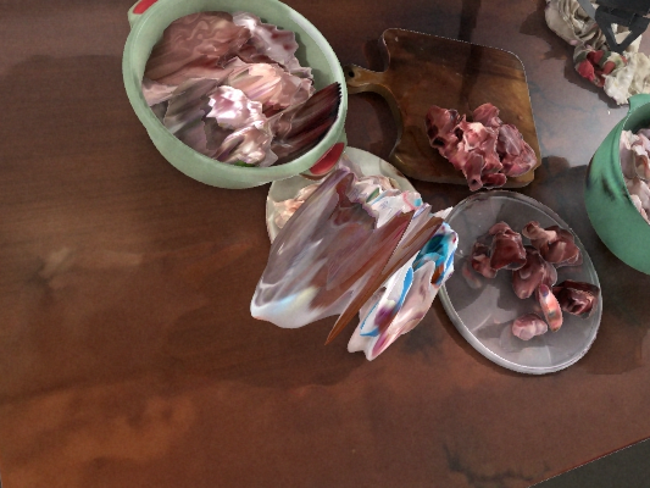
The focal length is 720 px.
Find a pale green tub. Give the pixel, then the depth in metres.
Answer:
(312, 166), 0.886 metres

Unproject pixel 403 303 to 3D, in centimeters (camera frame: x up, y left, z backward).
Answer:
(-7.4, -9.7, -89.3)

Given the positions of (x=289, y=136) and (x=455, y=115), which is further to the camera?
(x=455, y=115)

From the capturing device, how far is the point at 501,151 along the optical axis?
107.8 cm

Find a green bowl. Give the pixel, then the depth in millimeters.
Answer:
[625,234], 1046 millimeters

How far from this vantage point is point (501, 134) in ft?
3.556

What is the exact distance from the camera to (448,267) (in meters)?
0.945

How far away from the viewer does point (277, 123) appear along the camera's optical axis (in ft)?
3.032

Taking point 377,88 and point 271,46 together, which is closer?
point 271,46

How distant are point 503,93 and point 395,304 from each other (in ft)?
1.597

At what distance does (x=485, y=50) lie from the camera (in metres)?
1.192

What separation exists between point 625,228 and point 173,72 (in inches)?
26.27

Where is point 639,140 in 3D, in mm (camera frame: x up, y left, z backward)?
(160, -489, -1120)

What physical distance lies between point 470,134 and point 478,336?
287 millimetres

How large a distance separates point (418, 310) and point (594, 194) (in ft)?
1.252

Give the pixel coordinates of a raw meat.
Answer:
(276, 81)

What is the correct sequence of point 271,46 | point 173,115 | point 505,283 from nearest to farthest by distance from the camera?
point 173,115, point 271,46, point 505,283

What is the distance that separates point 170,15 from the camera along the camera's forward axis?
2.988 ft

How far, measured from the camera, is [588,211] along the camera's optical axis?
111.3 centimetres

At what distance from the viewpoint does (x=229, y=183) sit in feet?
2.955
